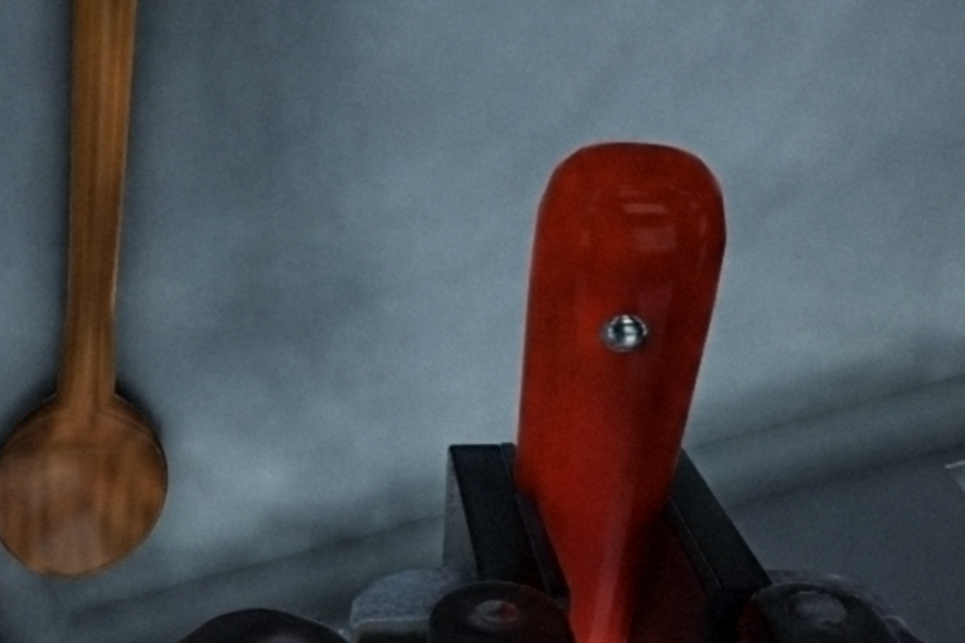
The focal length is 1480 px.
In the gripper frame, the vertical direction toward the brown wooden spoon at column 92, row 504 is down.
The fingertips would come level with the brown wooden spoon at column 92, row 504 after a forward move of 0.177 meters.
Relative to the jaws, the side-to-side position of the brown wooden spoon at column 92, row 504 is 0.082 meters to the left.
